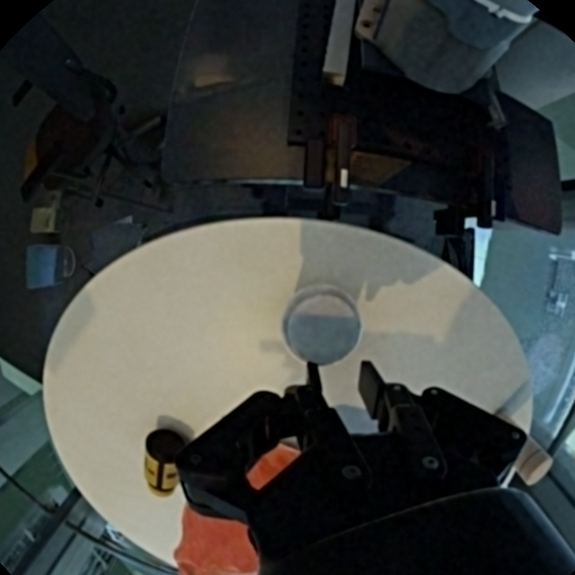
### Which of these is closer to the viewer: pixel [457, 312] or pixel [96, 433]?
pixel [457, 312]

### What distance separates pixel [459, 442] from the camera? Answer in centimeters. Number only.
9.0

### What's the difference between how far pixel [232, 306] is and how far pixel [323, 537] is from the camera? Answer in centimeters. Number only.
20.7

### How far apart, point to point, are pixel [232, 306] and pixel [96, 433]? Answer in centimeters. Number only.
31.9

